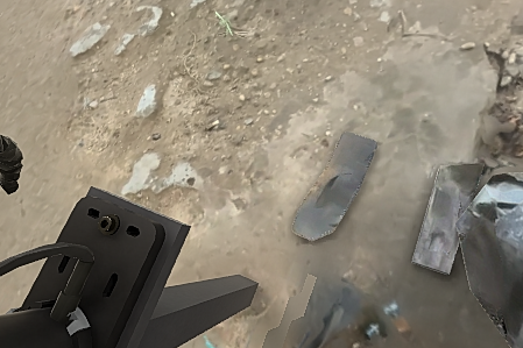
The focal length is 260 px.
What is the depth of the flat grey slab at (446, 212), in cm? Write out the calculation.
Physical size ≈ 19.8 cm
Endpoints: (428, 268), (462, 164)
Size in pixels = √((462 - 428)² + (268 - 164)²) = 109 px
Distance from the camera = focal length × physical size / size in pixels = 260 × 19.8 / 109 = 47.2 cm
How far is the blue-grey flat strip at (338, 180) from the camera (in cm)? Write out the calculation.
Physical size ≈ 23.7 cm
Endpoints: (305, 238), (365, 137)
Size in pixels = √((365 - 305)² + (238 - 137)²) = 117 px
Distance from the camera = focal length × physical size / size in pixels = 260 × 23.7 / 117 = 52.7 cm
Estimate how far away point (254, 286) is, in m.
0.488
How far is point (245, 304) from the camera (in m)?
0.465
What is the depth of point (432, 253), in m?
0.448
